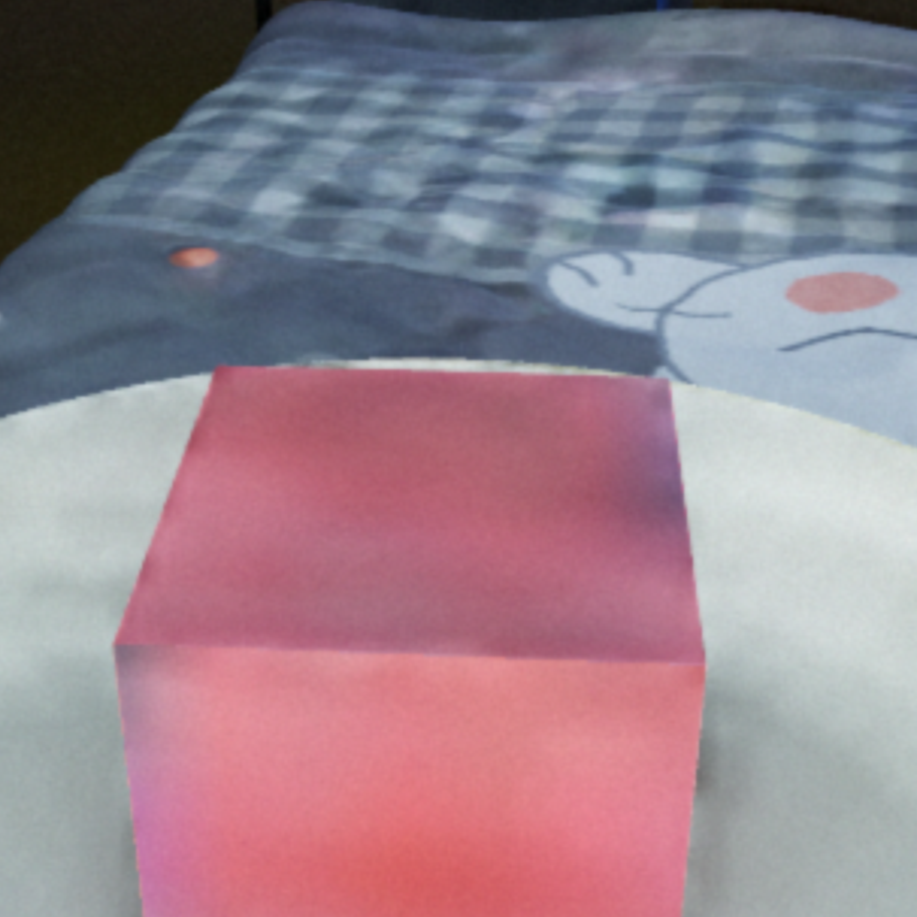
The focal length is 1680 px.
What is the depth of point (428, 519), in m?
0.16
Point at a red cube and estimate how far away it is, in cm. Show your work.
Location: (437, 667)
Edge pixels: (118, 686), (704, 686)
Size in pixels = 704 − 118 = 586 px
True size ≈ 4.9 cm
Depth = focal length × true size ÷ size in pixels = 1680 × 4.9 ÷ 586 = 14.0 cm
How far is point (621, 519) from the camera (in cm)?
15.7
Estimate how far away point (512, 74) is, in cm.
44.7
